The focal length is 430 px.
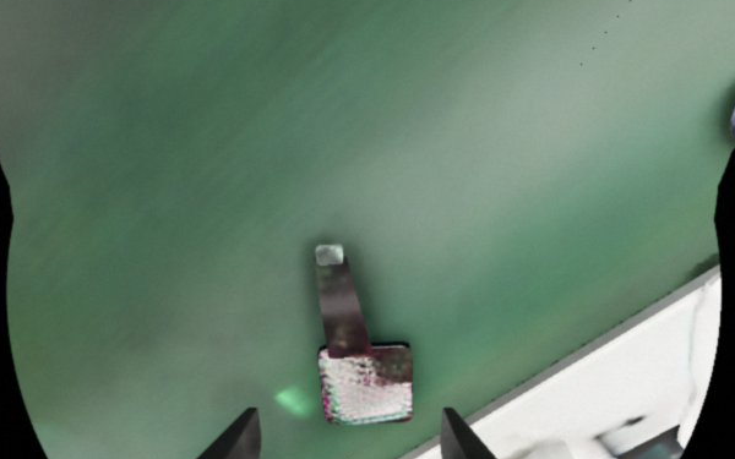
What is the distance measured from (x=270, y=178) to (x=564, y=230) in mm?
92

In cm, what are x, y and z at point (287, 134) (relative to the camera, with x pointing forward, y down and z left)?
(12.4, -2.8, 2.3)

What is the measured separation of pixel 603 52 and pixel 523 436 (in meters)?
0.133

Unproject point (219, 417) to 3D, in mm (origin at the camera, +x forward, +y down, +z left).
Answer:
(165, 72, 57)

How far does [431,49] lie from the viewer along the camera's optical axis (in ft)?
0.378

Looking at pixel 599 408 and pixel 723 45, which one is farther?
pixel 599 408

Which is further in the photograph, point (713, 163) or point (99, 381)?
point (99, 381)

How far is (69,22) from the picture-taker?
0.370 ft

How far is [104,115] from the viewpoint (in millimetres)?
122

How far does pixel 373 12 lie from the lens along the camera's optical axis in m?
0.112

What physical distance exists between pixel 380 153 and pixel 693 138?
0.296ft

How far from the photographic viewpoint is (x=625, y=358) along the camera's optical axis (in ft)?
0.485

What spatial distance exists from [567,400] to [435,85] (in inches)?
4.72

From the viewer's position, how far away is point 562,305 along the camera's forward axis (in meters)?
0.146

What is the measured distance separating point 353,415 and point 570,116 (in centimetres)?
12.4

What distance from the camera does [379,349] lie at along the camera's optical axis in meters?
0.147

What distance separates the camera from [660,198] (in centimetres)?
13.1

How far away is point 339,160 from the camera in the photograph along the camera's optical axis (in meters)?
0.127

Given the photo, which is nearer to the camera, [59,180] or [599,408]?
[59,180]

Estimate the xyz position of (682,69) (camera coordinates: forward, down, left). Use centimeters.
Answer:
(11.7, -4.4, -8.6)

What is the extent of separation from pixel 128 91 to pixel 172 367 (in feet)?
0.316
